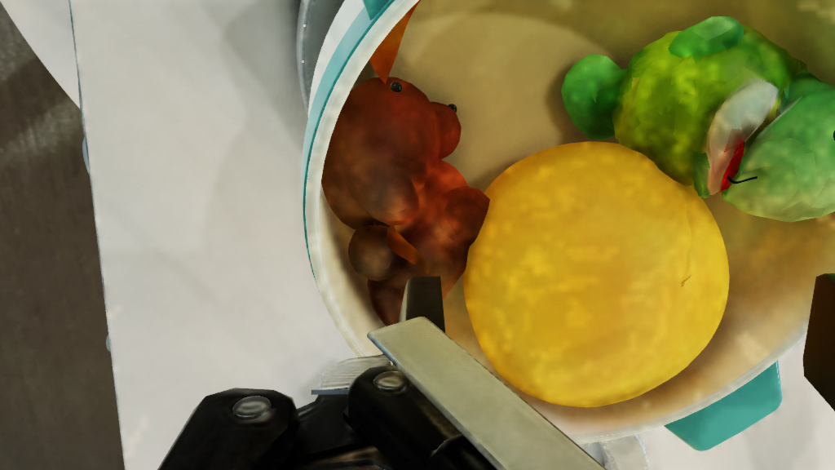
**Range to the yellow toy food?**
approximately 18.2 cm

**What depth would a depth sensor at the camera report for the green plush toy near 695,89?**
approximately 18.9 cm

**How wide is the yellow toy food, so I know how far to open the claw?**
approximately 6.0 cm

